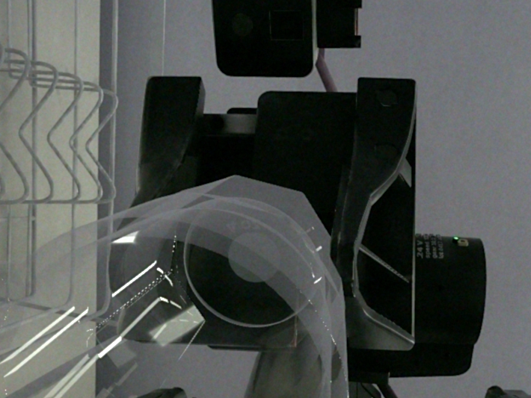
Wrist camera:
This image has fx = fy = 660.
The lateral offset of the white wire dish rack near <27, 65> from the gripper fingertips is 6.2 in left.
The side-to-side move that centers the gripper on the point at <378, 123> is 0.7 in right.
